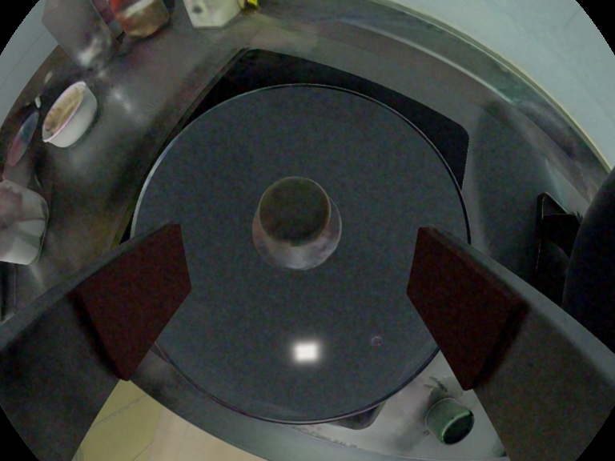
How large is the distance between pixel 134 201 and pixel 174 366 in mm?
176

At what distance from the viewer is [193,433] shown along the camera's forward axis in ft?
2.646

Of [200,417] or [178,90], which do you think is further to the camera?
[178,90]

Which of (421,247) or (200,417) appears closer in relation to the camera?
(421,247)

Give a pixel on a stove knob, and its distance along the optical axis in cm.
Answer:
(444, 425), 14.5 cm

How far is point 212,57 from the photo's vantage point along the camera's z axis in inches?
10.79

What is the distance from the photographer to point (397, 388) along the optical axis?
0.548 ft

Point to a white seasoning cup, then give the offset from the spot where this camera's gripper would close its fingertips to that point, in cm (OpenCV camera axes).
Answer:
[67, 126], offset (-33.7, -15.6, 13.2)

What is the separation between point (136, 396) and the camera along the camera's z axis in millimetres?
505

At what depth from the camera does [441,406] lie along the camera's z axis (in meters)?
0.169

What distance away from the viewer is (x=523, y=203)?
223 millimetres

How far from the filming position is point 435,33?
0.244 meters

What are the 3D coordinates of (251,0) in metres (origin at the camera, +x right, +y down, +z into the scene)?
(-0.092, -0.382, 0.269)

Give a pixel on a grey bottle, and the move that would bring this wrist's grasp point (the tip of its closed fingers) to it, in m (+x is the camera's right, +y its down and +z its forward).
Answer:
[103, 46], offset (-0.397, -0.370, 0.186)

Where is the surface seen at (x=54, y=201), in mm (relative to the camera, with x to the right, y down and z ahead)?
(-391, -45, 229)

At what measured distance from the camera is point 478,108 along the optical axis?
0.251 meters

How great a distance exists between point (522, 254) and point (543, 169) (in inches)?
6.22

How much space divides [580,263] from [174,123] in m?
0.440

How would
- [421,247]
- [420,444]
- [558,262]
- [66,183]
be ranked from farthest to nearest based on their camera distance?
1. [66,183]
2. [558,262]
3. [420,444]
4. [421,247]

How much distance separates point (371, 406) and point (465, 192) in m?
0.231
